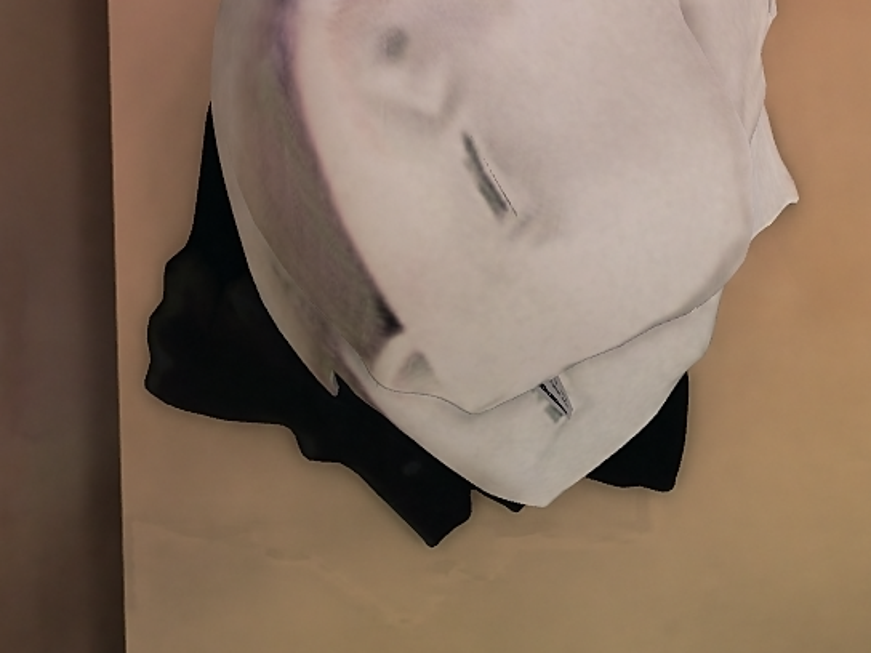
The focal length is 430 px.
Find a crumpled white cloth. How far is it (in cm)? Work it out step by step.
Position in the image: (548, 205)
Edge pixels: (238, 186), (700, 50)
Span in the image = √((700 − 238)² + (186 − 50)²) = 482 px
True span ≈ 16.8 cm
Depth = focal length × true span ÷ span in the image = 430 × 16.8 ÷ 482 = 15.0 cm
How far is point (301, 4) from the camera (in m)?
0.117
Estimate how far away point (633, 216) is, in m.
0.146
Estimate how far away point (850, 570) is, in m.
0.269
